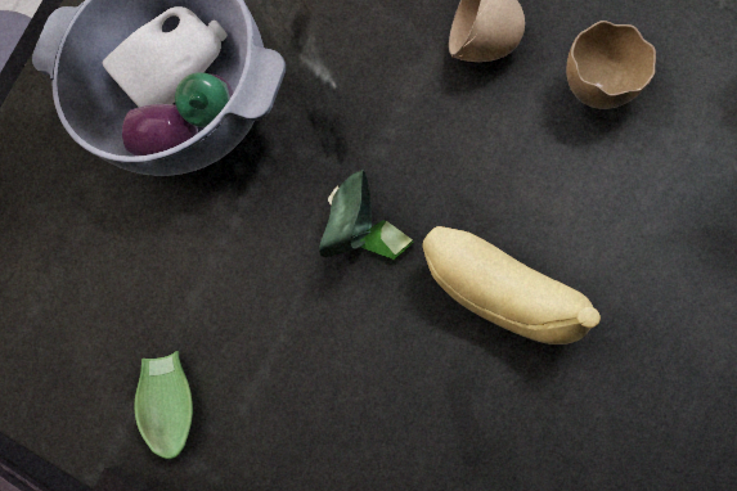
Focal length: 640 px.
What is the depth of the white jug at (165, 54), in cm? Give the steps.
True size ≈ 6.2 cm
Opposite edges: (126, 93), (200, 20)
Apparent size = √((200 − 126)² + (93 − 20)²) = 104 px
Distance from the camera = focal length × true size ÷ apparent size = 640 × 6.2 ÷ 104 = 38.2 cm
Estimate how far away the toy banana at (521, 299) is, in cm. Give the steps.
True size ≈ 8.7 cm
Opposite edges: (423, 245), (586, 335)
Apparent size = √((586 − 423)² + (335 − 245)²) = 186 px
Distance from the camera = focal length × true size ÷ apparent size = 640 × 8.7 ÷ 186 = 29.9 cm
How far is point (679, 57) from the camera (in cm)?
34.4
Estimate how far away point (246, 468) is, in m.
0.35
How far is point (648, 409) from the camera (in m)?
0.31
